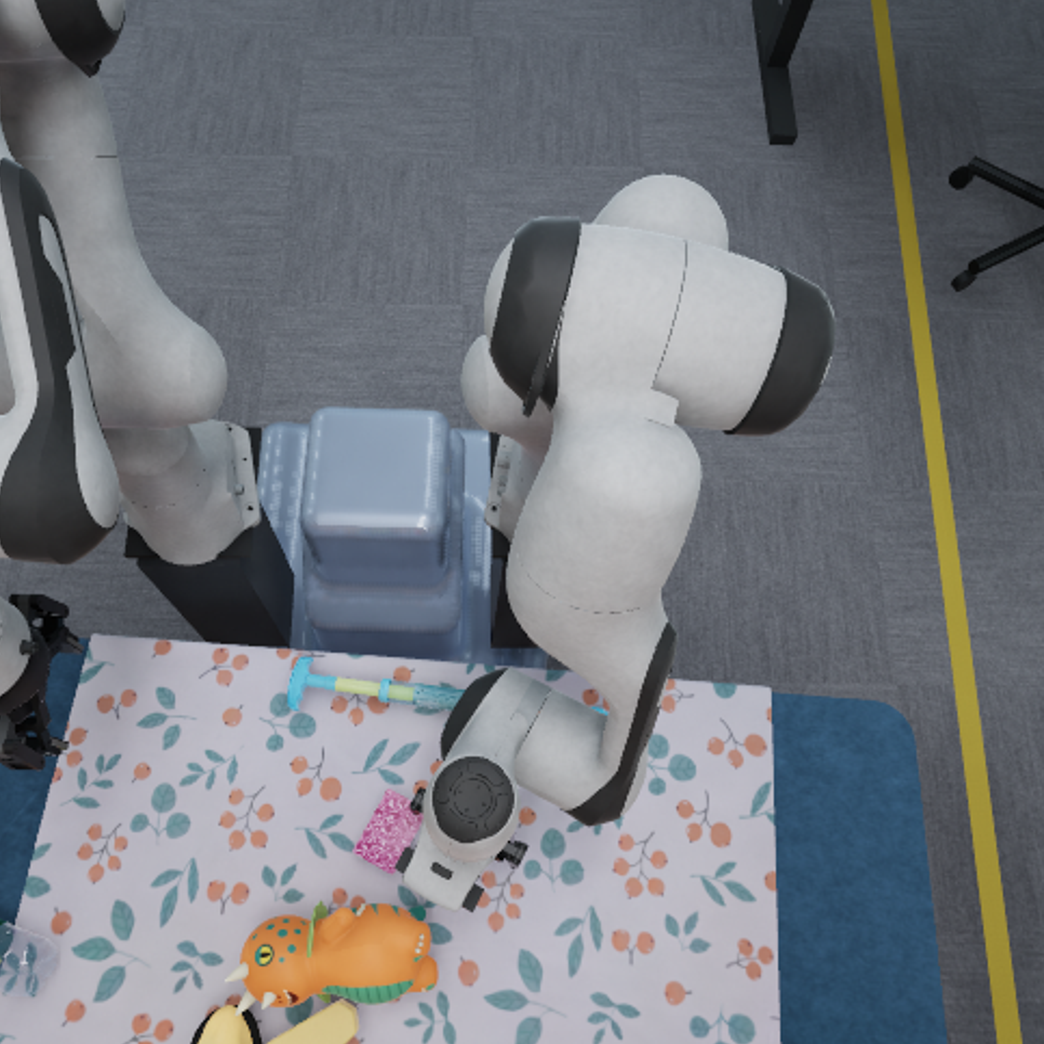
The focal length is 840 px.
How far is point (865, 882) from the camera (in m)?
1.014
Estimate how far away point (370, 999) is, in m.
0.889
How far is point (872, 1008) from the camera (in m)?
0.967
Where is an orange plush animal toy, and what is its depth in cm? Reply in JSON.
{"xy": [284, 962], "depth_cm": 88.7}
